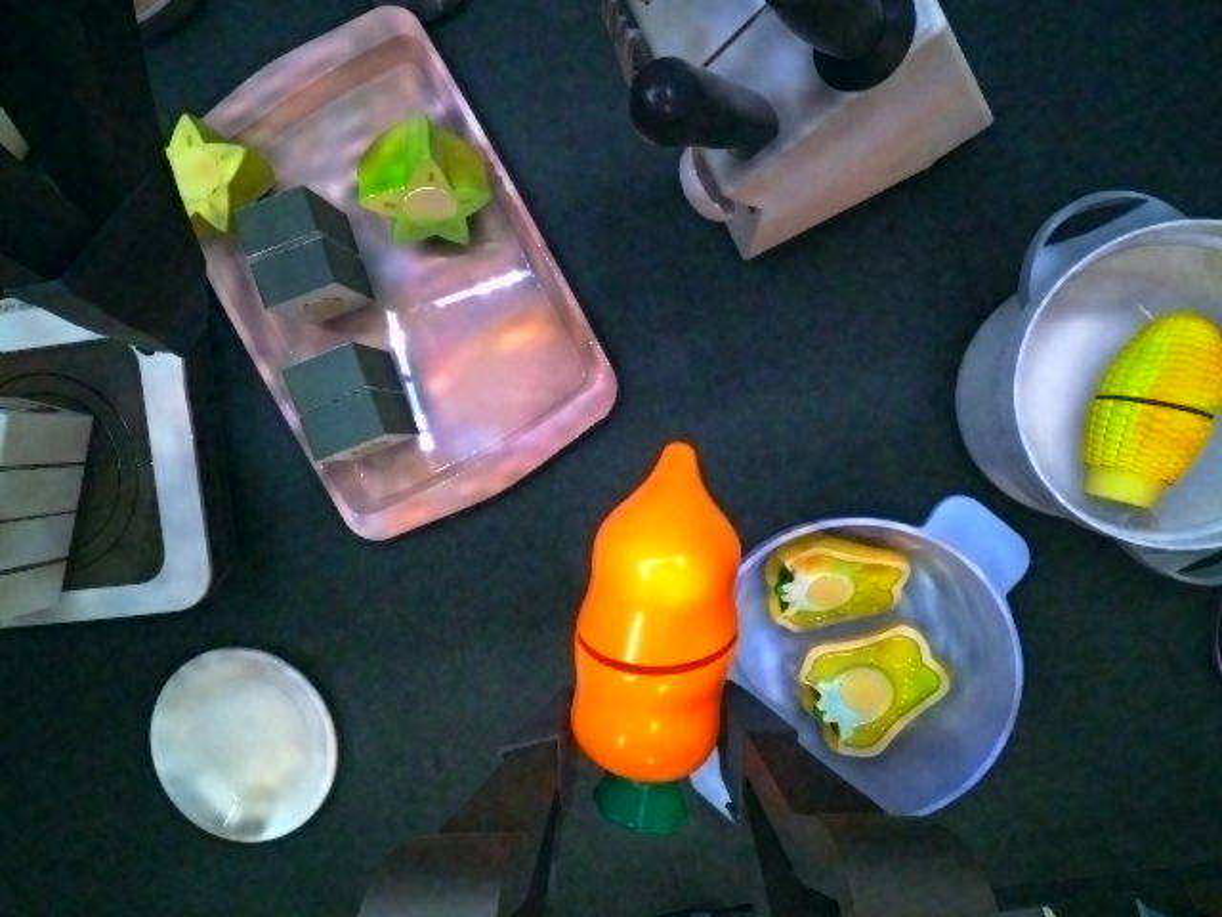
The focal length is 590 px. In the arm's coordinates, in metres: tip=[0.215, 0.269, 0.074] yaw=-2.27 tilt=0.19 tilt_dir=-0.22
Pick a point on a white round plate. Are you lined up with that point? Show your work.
White round plate: pixel (258, 726)
Going straight down, the gripper lands at: (655, 579)
Gap right in the picture ≈ -0.204 m
Gap up in the picture ≈ -0.080 m
Picture right, in the arm's axes = (cos(yaw), sin(yaw)) = (cos(-2.27), sin(-2.27)) = (-0.644, -0.765)
Picture up, in the arm's axes = (-sin(yaw), cos(yaw)) = (0.765, -0.644)
Move = gap right * picture right + gap up * picture up = -0.204 * (-0.644, -0.765) + (-0.080) * (0.765, -0.644) = (0.070, 0.208) m
Target = tip + move = (0.215, 0.269) + (0.070, 0.208) = (0.285, 0.477) m
Length of the move = sqrt(0.070^2 + 0.208^2) = 0.219 m
Lined up (within 0.02 m)? 0.219 >= 0.02, so no
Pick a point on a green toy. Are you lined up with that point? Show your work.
Green toy: pixel (428, 188)
Going straight down, the gripper lands at: (655, 579)
Gap right in the picture ≈ -0.093 m
Gap up in the picture ≈ 0.171 m
Picture right, in the arm's axes = (cos(yaw), sin(yaw)) = (cos(-2.27), sin(-2.27)) = (-0.644, -0.765)
Picture up, in the arm's axes = (-sin(yaw), cos(yaw)) = (0.765, -0.644)
Move = gap right * picture right + gap up * picture up = -0.093 * (-0.644, -0.765) + 0.171 * (0.765, -0.644) = (0.191, -0.039) m
Target = tip + move = (0.215, 0.269) + (0.191, -0.039) = (0.406, 0.230) m
Length of the move = sqrt(0.191^2 + (-0.039)^2) = 0.195 m
Lined up (within 0.02 m)? 0.195 >= 0.02, so no
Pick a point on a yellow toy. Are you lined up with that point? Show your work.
Yellow toy: pixel (1184, 365)
Going straight down, the gripper lands at: (655, 579)
Gap right in the picture ≈ 0.201 m
Gap up in the picture ≈ 0.096 m
Picture right, in the arm's axes = (cos(yaw), sin(yaw)) = (cos(-2.27), sin(-2.27)) = (-0.644, -0.765)
Picture up, in the arm's axes = (-sin(yaw), cos(yaw)) = (0.765, -0.644)
Move = gap right * picture right + gap up * picture up = 0.201 * (-0.644, -0.765) + 0.096 * (0.765, -0.644) = (-0.056, -0.216) m
Target = tip + move = (0.215, 0.269) + (-0.056, -0.216) = (0.159, 0.053) m
Length of the move = sqrt((-0.056)^2 + (-0.216)^2) = 0.223 m
Lined up (within 0.02 m)? 0.223 >= 0.02, so no
